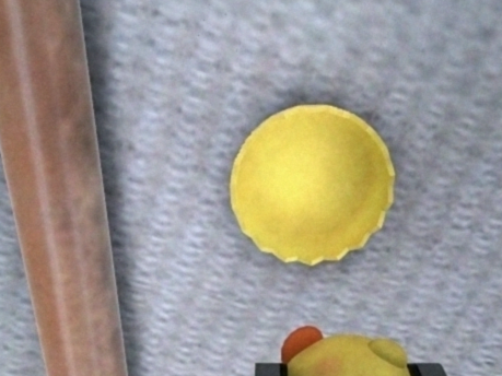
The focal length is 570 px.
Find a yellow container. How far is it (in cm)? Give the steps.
Position in the image: (313, 174)
Edges: (254, 242), (370, 126)
Apparent size = √((370 − 254)² + (242 − 126)²) = 164 px
Actual size ≈ 4.7 cm
Distance from the camera = focal length × actual size / apparent size = 570 × 4.7 / 164 = 16.3 cm
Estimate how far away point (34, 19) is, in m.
0.135
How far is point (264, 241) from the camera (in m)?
0.172
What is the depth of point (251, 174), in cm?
17.2
